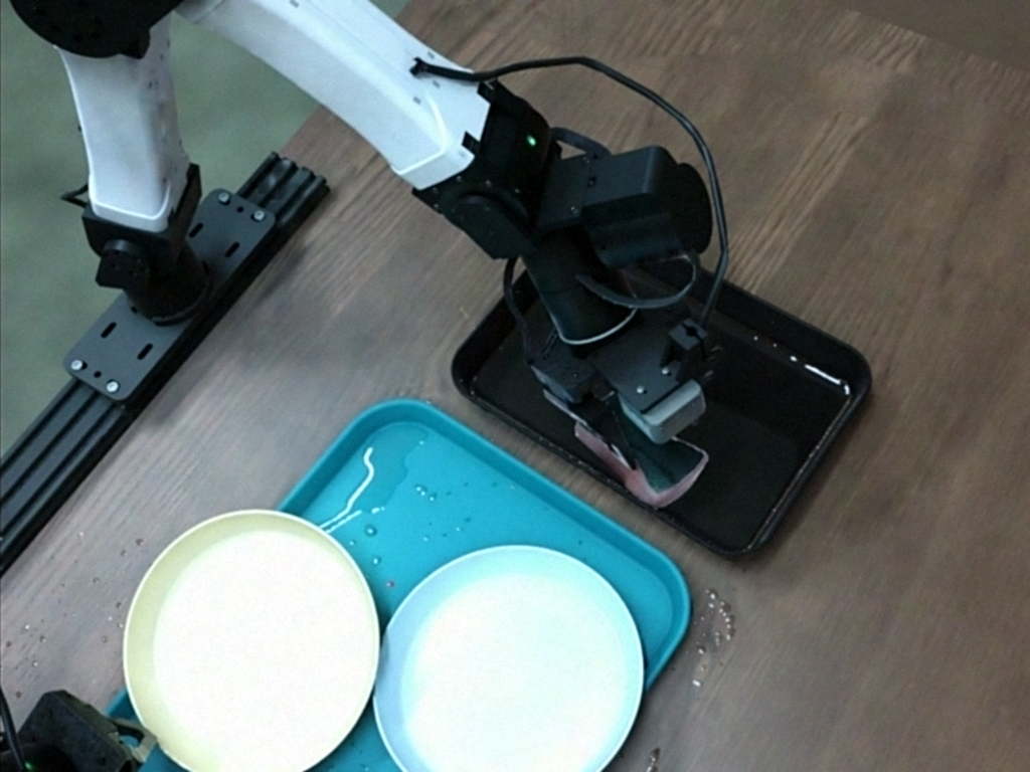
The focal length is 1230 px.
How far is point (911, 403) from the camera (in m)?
0.912
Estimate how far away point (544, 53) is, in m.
1.113
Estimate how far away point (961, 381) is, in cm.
91.6
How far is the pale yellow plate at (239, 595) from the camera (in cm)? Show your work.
Physical size ≈ 18.1 cm
Edges: (123, 641), (379, 641)
Size in pixels = 379 − 123 = 256 px
Depth = focal length × physical size / size in pixels = 1230 × 18.1 / 256 = 87.0 cm
